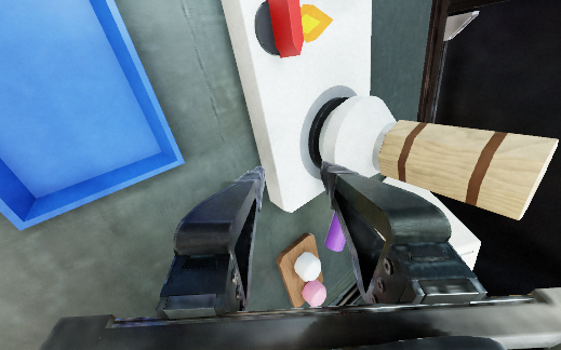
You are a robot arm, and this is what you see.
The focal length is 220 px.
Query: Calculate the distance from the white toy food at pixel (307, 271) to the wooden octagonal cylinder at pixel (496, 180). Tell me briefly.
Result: Best guess: 19.0 cm.
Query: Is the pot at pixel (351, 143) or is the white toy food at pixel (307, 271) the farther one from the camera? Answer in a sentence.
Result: The white toy food sits farther back.
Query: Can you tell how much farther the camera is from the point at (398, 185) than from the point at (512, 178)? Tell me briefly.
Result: Roughly 22.0 cm.
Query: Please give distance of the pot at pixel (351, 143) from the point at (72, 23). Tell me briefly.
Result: Around 17.3 cm, point to point.
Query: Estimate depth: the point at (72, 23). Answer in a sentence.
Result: The point at (72, 23) sits about 10.0 cm away.
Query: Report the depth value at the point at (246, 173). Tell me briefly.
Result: 12.6 cm from the camera.
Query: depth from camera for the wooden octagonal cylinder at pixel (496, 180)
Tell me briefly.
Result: Estimated at 11.1 cm.
